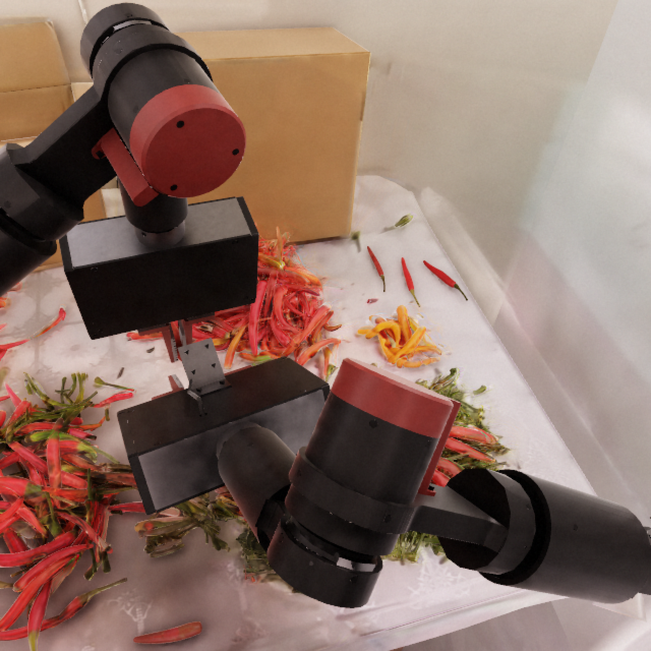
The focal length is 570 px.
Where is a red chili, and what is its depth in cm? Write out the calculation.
Pixel: (148, 638)
Edge pixels: (141, 642), (202, 627)
Apparent size = √((202 − 141)² + (642 − 627)²) = 63 px
Actual size ≈ 4.9 cm
Depth = focal length × actual size ÷ apparent size = 570 × 4.9 ÷ 63 = 44.3 cm
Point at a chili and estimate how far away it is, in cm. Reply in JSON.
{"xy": [320, 310], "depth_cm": 72.2}
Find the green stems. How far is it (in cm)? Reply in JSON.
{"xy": [155, 538], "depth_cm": 51.9}
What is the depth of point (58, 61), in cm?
74.0
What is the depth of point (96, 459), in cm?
57.4
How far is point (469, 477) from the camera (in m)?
0.305
